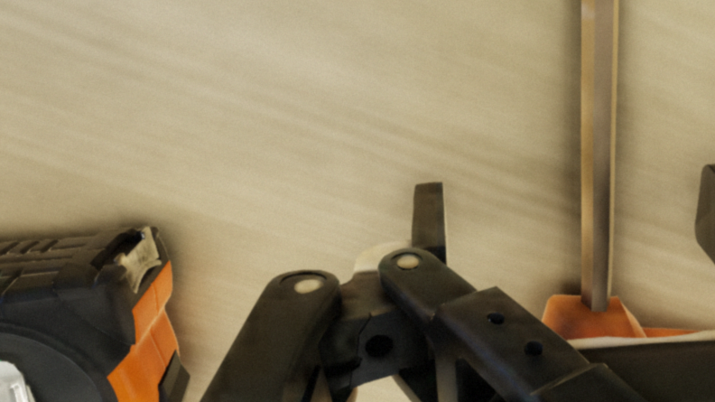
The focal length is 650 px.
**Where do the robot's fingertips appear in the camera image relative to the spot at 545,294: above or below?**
above

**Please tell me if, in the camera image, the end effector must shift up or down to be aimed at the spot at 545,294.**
down

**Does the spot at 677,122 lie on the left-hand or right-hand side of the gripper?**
right

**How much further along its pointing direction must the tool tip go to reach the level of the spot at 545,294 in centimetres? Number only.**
0.9

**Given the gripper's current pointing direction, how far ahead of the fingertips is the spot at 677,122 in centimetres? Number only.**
1.0

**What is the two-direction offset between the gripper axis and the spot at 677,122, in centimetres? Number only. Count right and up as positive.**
(3.1, 1.7)

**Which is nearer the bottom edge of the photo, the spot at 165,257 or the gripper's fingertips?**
the spot at 165,257

